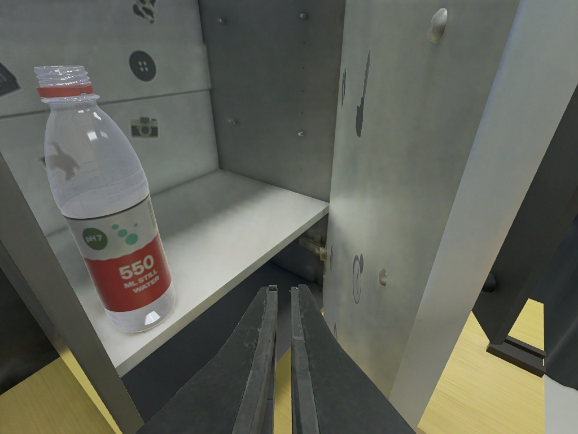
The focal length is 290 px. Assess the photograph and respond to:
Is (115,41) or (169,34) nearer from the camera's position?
(115,41)

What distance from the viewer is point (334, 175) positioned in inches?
16.02

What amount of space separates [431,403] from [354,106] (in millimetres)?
560

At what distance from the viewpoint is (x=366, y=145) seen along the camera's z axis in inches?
7.16

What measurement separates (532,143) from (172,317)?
11.87 inches

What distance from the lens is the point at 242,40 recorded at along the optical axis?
0.463 metres

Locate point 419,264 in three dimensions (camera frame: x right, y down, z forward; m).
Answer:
(0.041, 0.015, 0.090)

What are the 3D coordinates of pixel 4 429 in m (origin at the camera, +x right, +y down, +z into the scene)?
(-0.485, 0.363, 0.491)

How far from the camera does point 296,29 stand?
1.318 ft

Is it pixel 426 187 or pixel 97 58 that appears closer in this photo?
pixel 426 187

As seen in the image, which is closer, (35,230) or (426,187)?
(426,187)

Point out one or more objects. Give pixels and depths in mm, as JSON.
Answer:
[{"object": "clear plastic water bottle", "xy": [102, 165], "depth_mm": 194}]

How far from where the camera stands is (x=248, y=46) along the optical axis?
0.460 m

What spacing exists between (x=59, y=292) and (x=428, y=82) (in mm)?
209

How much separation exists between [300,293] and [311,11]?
0.414 meters

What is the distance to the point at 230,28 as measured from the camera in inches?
18.38

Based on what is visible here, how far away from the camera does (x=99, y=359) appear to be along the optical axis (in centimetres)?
19.8

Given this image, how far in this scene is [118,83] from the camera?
42.5cm
